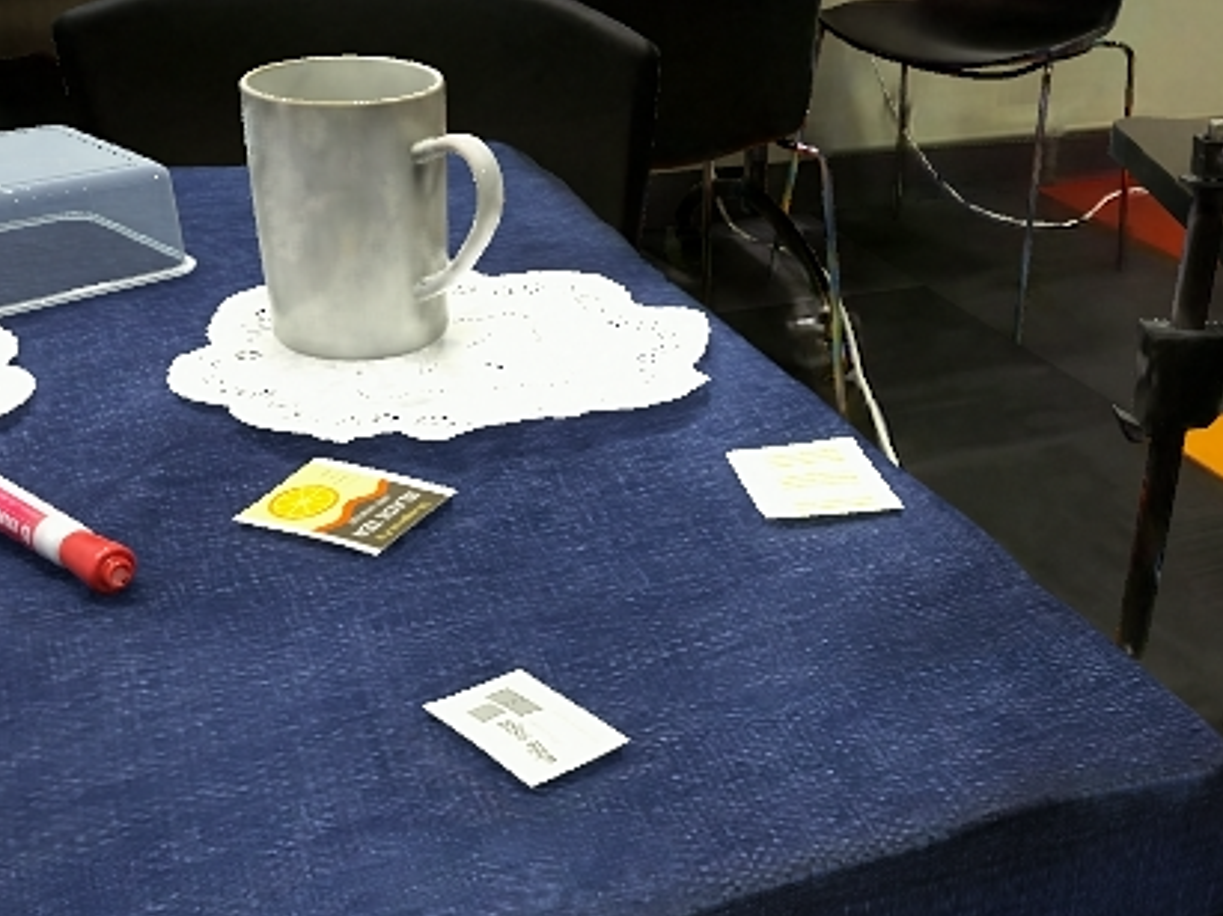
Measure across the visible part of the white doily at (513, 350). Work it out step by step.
Real size ≈ 25.0 cm
Edge pixels: (170, 375), (708, 337)
Size in the image = sqrt((708 - 170)^2 + (375 - 337)^2) = 539 px
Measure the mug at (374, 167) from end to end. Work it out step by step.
Real size ≈ 14.6 cm
Edge pixels: (360, 57), (398, 356)
Size in the image = sqrt((398 - 360)^2 + (356 - 57)^2) = 301 px
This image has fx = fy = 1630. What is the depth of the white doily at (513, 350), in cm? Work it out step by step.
Distance from the camera = focal length * real size / size in the image = 1630 * 25.0 / 539 = 75.6 cm
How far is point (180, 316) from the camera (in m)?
0.818
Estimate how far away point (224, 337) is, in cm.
78.6
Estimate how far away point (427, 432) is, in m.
0.671
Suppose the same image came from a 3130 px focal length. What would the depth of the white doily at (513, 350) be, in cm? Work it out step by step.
Distance from the camera = focal length * real size / size in the image = 3130 * 25.0 / 539 = 145.2 cm
